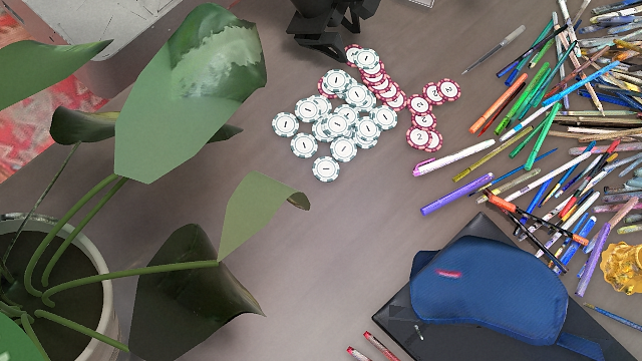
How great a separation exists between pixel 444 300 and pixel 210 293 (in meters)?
0.396

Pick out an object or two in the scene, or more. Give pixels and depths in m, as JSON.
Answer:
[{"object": "white poker chip", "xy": [338, 76], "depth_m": 1.141}, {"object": "pot plant", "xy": [197, 294], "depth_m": 0.747}, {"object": "blue pencil case", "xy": [506, 297], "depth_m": 1.044}]

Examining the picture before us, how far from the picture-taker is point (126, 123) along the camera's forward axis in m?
0.683

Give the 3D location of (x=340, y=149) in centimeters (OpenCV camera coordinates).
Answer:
(2.9, -4.5, 110.9)

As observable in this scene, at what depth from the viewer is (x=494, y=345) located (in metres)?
1.033

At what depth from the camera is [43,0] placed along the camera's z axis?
5.527ft

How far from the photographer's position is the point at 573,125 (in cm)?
117.7

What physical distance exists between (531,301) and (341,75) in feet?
1.392

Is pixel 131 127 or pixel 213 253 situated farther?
pixel 213 253

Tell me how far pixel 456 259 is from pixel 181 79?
0.510 meters

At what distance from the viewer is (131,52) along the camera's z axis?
172.0 cm

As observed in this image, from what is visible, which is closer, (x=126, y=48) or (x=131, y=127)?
(x=131, y=127)

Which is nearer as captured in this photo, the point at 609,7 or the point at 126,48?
the point at 609,7

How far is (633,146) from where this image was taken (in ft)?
3.837

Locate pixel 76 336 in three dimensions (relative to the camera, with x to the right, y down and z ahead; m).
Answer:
(-0.243, 0.155, 0.758)

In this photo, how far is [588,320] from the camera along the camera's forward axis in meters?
1.064

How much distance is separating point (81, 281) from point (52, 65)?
231 millimetres

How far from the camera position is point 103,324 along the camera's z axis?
0.737 m
